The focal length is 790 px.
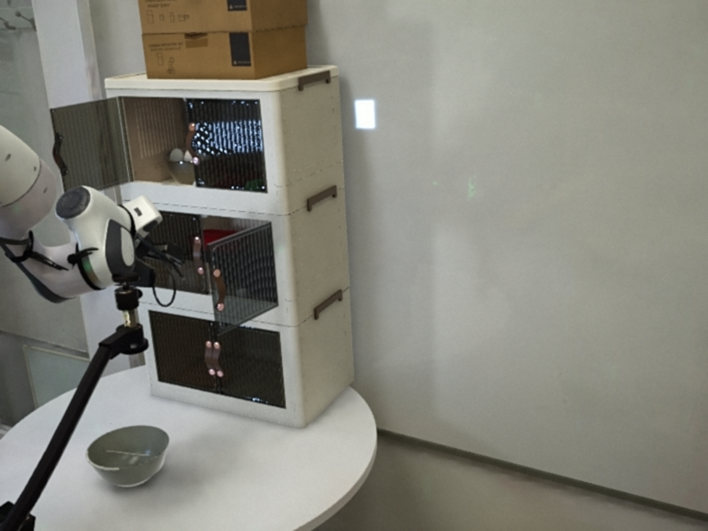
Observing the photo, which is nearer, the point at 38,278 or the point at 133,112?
the point at 38,278

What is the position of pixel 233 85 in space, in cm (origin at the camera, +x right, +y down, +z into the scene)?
(-25.5, -38.2, 168.4)

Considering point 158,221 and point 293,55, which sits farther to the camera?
point 293,55

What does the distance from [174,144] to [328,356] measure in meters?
0.689

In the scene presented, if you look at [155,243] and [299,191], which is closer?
[155,243]

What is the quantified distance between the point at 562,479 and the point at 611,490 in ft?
0.381

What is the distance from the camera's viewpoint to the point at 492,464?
2.026 metres

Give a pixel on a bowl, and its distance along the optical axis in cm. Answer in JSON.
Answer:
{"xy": [116, 455], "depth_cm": 179.2}

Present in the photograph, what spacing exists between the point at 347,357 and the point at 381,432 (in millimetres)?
255

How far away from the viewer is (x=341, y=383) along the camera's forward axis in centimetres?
207.3

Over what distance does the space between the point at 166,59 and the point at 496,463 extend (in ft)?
4.154

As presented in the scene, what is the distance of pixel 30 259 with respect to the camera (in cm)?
135.6

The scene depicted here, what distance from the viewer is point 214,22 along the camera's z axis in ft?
5.602

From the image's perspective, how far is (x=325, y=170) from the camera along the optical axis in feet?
6.138

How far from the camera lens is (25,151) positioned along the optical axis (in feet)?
3.888

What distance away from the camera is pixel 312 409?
76.53 inches

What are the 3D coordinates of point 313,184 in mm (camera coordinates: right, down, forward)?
(-92, -185, 1827)

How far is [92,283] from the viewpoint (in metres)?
1.404
